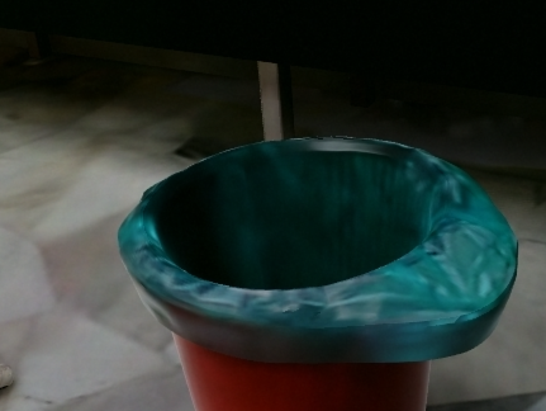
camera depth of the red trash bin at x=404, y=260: 576mm
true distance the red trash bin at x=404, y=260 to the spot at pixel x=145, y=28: 721mm
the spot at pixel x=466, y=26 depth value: 952mm
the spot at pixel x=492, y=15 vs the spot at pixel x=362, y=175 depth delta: 161mm
